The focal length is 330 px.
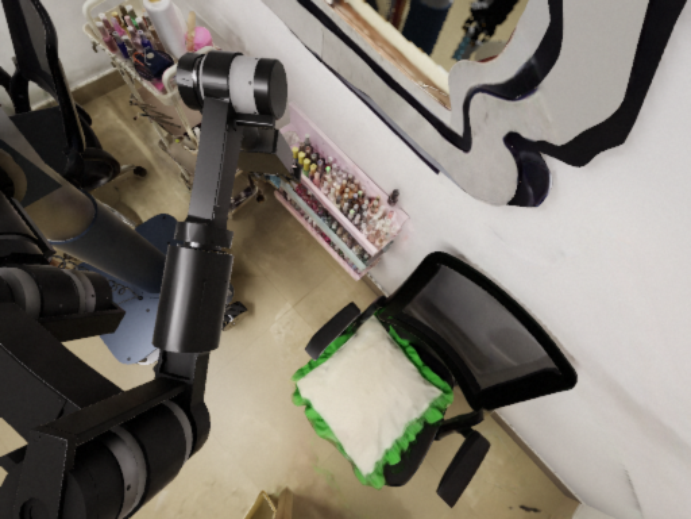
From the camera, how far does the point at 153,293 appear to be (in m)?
1.33

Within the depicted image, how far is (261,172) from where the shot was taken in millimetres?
602

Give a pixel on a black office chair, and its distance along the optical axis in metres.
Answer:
(447, 310), 1.005 metres

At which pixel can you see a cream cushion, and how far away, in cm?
[379, 418], 110.0 cm

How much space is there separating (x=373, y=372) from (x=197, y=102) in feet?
3.26

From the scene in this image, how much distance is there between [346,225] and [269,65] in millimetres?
751

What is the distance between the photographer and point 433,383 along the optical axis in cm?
121.2

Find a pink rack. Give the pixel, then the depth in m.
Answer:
(338, 156), 1.083 m

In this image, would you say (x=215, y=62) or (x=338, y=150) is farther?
(x=338, y=150)

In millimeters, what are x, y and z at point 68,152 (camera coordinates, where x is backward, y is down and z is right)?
(-1153, -372, -962)

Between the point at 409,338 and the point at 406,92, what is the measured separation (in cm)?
87.9

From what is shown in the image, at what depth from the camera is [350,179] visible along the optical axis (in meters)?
1.07

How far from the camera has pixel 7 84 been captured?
51.45 inches

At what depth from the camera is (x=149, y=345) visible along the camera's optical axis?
1.28m

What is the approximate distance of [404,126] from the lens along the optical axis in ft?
2.35

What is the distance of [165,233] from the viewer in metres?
1.43

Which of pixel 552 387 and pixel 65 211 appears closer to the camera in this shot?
pixel 65 211

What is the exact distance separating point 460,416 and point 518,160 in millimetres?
910

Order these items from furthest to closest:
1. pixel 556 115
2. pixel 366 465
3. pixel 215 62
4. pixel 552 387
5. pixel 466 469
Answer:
pixel 366 465, pixel 466 469, pixel 552 387, pixel 556 115, pixel 215 62

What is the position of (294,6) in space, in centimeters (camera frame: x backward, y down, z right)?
(-73.2, -55.7, -11.1)
